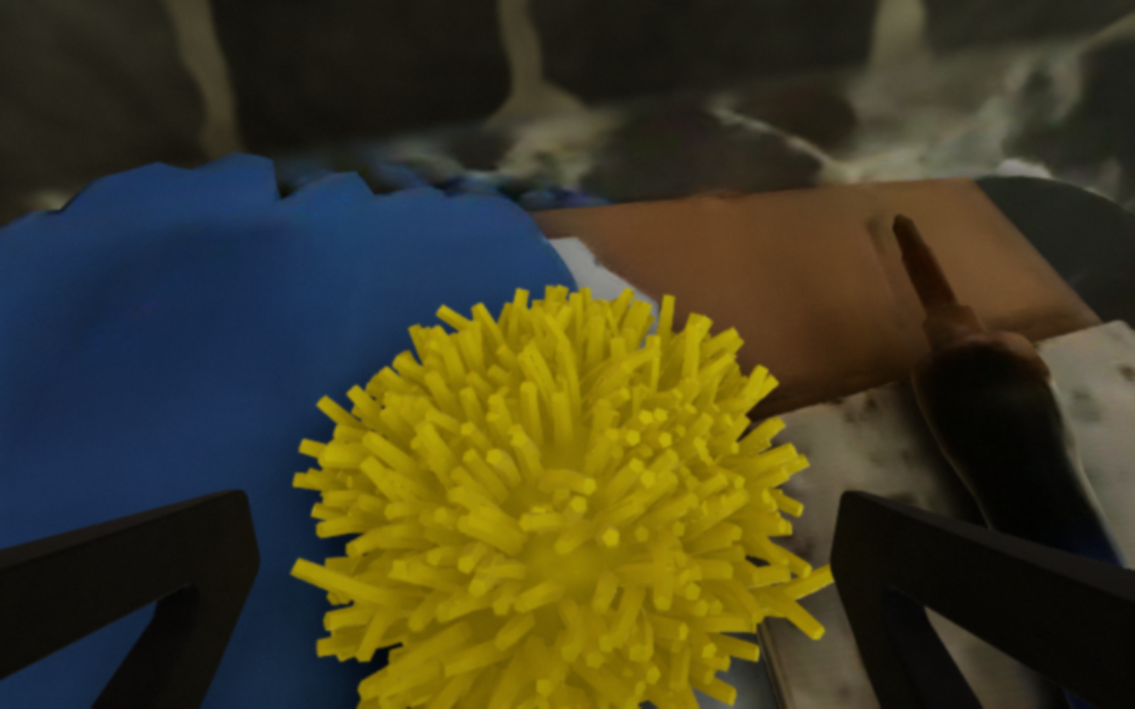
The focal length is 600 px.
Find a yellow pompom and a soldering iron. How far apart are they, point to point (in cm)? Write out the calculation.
Yellow pompom: pixel (543, 489), depth ≈ 10.8 cm
Soldering iron: pixel (986, 420), depth ≈ 11.9 cm
Difference across the image ≈ 8.8 cm
Depth difference = 11.9 − 10.8 = 1.1 cm
Total distance = √(difference across the image² + depth difference²) = √(8.8² + 1.1²) = 8.9 cm
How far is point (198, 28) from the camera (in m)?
0.267
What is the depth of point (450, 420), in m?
0.106
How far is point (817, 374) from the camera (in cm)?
16.2
